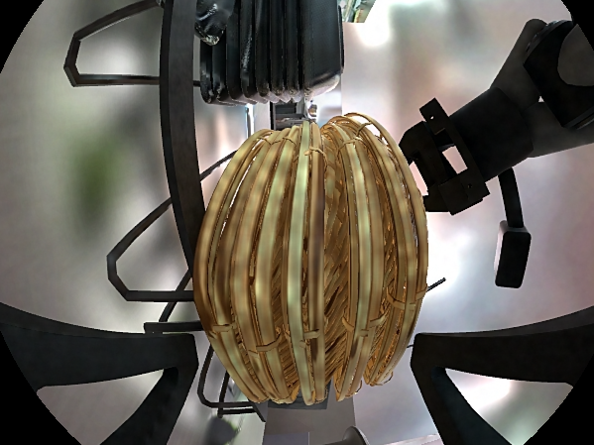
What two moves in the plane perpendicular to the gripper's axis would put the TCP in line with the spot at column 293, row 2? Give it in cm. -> The sideways and vertical offset from the gripper's axis to the spot at column 293, row 2 is 0.6 centimetres to the left and 17.2 centimetres up.
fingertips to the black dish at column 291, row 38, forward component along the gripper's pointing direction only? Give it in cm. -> About 2.7 centimetres, forward only.
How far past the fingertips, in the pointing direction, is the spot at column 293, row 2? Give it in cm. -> Approx. 1.7 centimetres.
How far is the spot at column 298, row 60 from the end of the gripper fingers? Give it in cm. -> About 14.3 centimetres.
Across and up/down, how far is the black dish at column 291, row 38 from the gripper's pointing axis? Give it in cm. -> Shift 0.7 centimetres to the left and 14.9 centimetres up.
